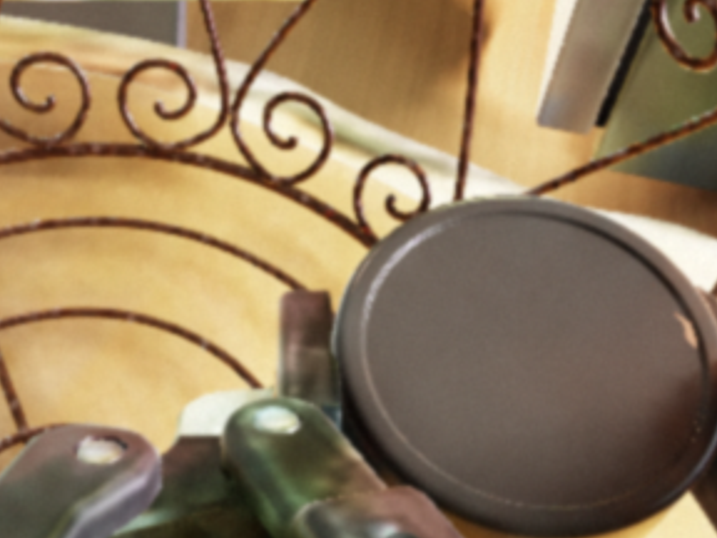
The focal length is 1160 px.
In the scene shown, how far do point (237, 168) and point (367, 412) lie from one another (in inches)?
6.71

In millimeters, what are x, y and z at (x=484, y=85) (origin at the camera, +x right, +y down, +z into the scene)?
(138, -202, 1302)

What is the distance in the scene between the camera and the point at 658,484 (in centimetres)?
13.6

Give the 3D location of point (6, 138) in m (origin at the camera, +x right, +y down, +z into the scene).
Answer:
(-0.096, -0.036, 0.314)

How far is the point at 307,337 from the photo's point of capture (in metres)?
0.15

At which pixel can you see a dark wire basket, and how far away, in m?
[56,148], 0.299 m

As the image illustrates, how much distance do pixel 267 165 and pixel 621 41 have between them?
0.83 m

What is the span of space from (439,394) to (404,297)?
0.55 inches

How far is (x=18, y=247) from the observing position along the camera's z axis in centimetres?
29.8

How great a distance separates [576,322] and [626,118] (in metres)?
1.07

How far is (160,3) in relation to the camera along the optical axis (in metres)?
1.03

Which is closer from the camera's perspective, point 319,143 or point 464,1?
point 319,143

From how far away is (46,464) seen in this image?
0.11 meters

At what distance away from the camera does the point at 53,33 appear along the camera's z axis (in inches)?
13.29

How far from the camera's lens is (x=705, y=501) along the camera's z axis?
15.1cm

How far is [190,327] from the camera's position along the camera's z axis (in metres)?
0.29

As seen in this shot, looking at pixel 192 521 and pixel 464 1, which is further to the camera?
pixel 464 1

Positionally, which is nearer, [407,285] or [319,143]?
[407,285]
